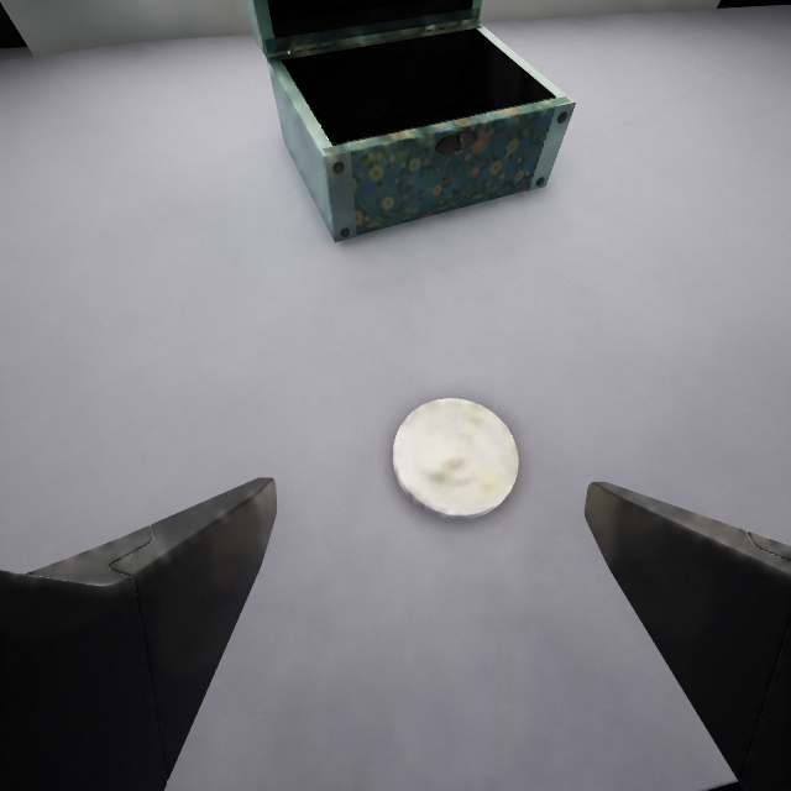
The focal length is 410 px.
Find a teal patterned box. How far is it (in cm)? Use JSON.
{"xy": [365, 109], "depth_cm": 31.3}
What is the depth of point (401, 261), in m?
0.26
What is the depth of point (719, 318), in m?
0.24
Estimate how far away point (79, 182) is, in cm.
29.0
